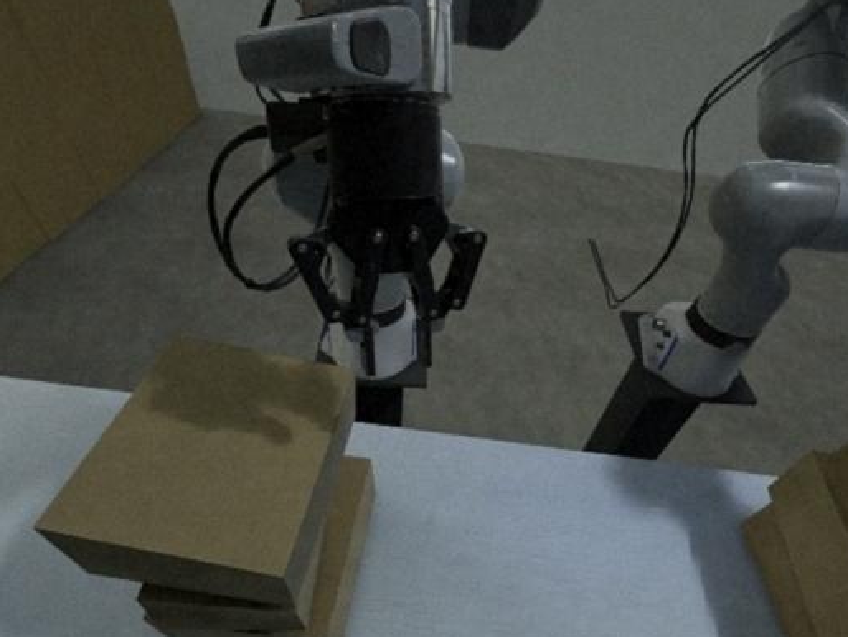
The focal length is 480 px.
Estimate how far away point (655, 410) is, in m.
0.99
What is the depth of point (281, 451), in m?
0.43
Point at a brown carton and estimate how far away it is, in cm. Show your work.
Pixel: (276, 438)
Edges: (172, 587), (218, 343)
Size in pixels = √((218 - 172)² + (587 - 343)²) = 248 px
True size ≈ 23.5 cm
Depth = focal length · true size / size in pixels = 480 · 23.5 / 248 = 45.5 cm
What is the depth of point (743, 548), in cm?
70.0
